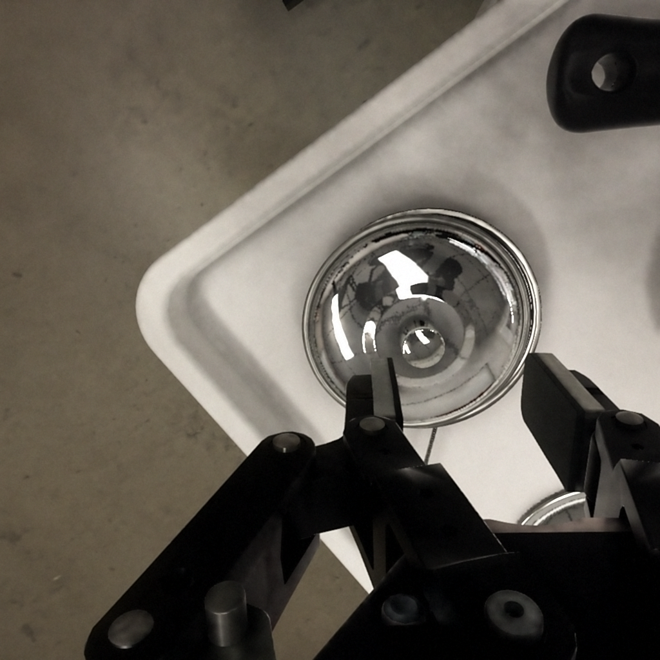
Comparing the black frying pan located at (568,82) and the silver lid located at (432,265), the smaller distance from the camera belongs to the black frying pan.
The picture puts the spot at (319,646) at a depth of 52 inches.
The picture puts the spot at (152,218) at a depth of 39 inches.
The range from the camera to the spot at (585,437) is 5 inches.
